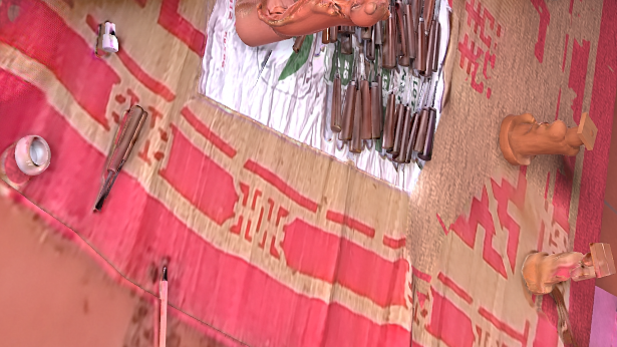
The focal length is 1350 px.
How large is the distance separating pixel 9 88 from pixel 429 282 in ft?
3.299

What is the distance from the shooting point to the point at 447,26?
2.624 metres

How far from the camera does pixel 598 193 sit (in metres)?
3.080

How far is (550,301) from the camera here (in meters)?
2.838

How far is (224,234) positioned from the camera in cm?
206.4

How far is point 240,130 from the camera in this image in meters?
2.117

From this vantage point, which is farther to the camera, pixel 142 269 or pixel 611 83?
pixel 611 83

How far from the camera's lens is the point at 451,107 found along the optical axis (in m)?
2.616

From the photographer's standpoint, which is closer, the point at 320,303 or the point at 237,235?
the point at 237,235

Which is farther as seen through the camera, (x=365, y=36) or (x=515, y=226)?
(x=515, y=226)

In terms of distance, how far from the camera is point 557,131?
8.813 ft

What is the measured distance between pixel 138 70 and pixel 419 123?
70.6 cm

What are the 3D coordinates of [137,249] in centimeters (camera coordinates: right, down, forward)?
(-23.9, 10.6, 190.9)

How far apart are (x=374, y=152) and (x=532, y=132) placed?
47.4 centimetres

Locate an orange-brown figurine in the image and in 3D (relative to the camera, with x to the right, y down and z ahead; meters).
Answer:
(517, 148), at (0.427, -0.050, 2.750)

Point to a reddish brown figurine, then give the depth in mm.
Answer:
(280, 10), 2092 mm

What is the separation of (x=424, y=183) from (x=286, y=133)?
415 millimetres

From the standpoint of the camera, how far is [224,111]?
2092 millimetres

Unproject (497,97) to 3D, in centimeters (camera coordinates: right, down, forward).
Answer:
(38.9, -15.6, 277.6)
